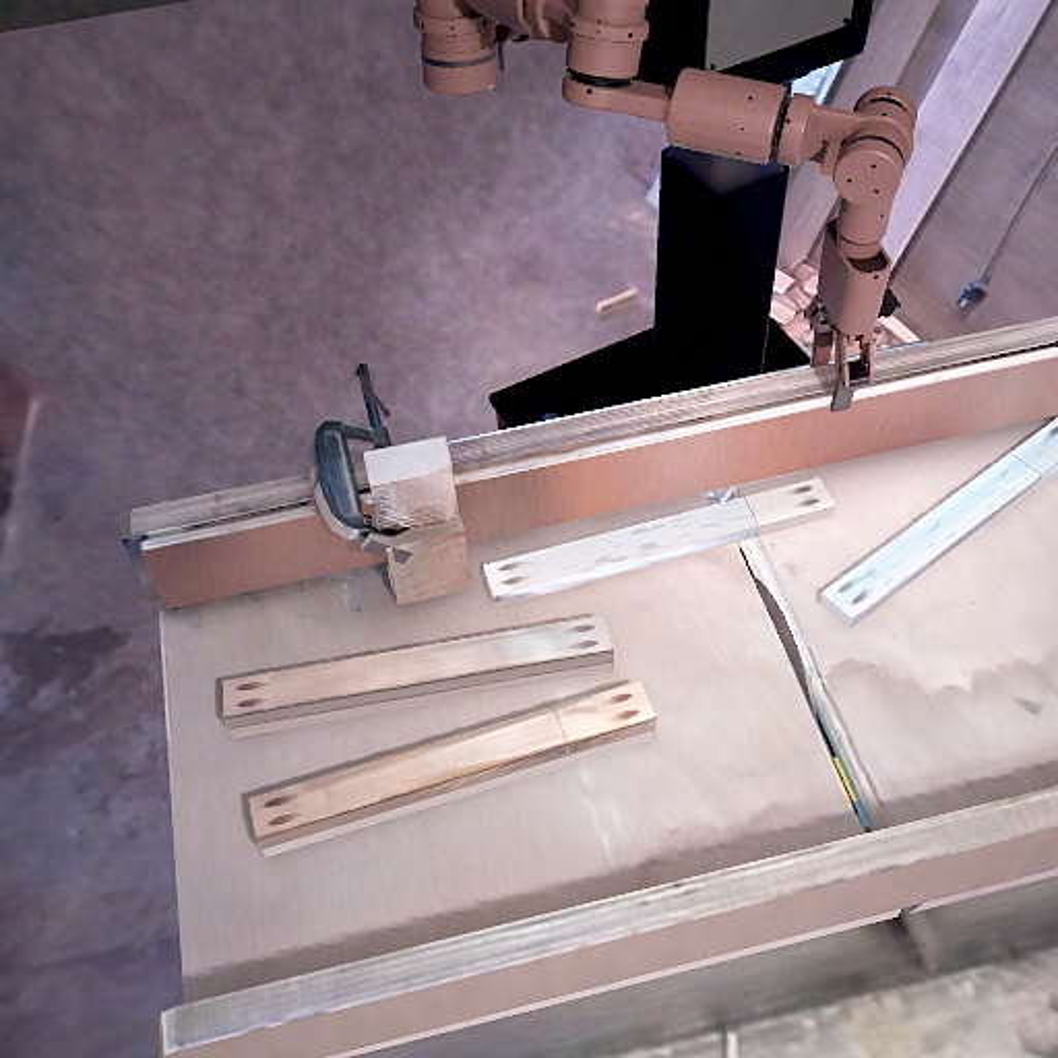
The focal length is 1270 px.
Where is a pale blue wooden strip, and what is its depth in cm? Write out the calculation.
Pixel: (901, 556)
Edge pixels: (917, 522), (944, 557)
Size in pixels = sqrt((944 - 917)^2 + (557 - 522)^2) = 44 px
Real size: about 4.7 cm
Depth = focal length * real size / size in pixels = 1270 * 4.7 / 44 = 135.7 cm
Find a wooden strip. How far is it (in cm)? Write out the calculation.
Pixel: (455, 693)
Edge pixels: (231, 732), (613, 665)
Size in pixels = sqrt((613 - 231)^2 + (732 - 665)^2) = 388 px
Real size: about 38.5 cm
Depth = focal length * real size / size in pixels = 1270 * 38.5 / 388 = 126.0 cm
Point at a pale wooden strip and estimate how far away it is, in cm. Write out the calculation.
Pixel: (612, 556)
Edge pixels: (488, 586), (754, 515)
Size in pixels = sqrt((754 - 488)^2 + (586 - 515)^2) = 275 px
Real size: about 30.0 cm
Depth = focal length * real size / size in pixels = 1270 * 30.0 / 275 = 138.5 cm
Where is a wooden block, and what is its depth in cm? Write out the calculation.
Pixel: (420, 515)
Edge pixels: (380, 528), (458, 513)
Size in pixels = sqrt((458 - 380)^2 + (528 - 513)^2) = 79 px
Real size: about 8.0 cm
Depth = focal length * real size / size in pixels = 1270 * 8.0 / 79 = 128.6 cm
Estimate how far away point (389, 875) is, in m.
1.17
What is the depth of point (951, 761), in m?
1.21
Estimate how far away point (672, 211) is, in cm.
186.3
